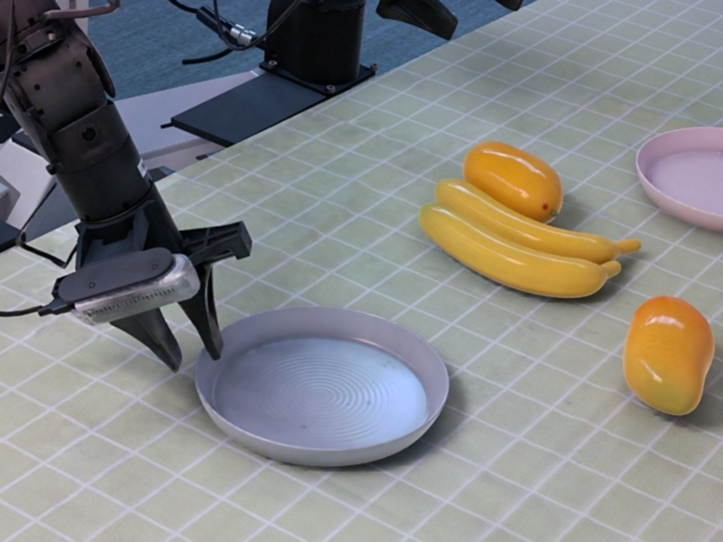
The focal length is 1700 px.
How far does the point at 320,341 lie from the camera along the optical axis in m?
1.306

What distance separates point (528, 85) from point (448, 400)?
1.896ft

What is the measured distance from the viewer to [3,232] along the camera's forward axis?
1.412 meters

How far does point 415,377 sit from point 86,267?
28.1 cm

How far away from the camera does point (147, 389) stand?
123.6cm

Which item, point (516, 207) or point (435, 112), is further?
point (435, 112)

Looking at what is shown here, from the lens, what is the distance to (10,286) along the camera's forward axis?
1.349 metres

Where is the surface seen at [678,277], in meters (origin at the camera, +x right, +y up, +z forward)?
(0.265, -0.006, 1.428)

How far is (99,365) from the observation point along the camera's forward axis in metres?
1.263

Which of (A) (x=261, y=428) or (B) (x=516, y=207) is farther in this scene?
(B) (x=516, y=207)

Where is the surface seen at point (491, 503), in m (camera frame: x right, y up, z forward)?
(0.088, -0.157, 1.151)

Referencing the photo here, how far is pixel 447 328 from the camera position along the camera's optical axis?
1.337 m

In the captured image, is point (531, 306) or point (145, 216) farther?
point (531, 306)

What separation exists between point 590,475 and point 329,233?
371mm

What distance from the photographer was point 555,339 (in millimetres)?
1335

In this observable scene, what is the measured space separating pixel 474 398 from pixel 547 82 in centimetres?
58.4

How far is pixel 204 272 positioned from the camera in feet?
3.883
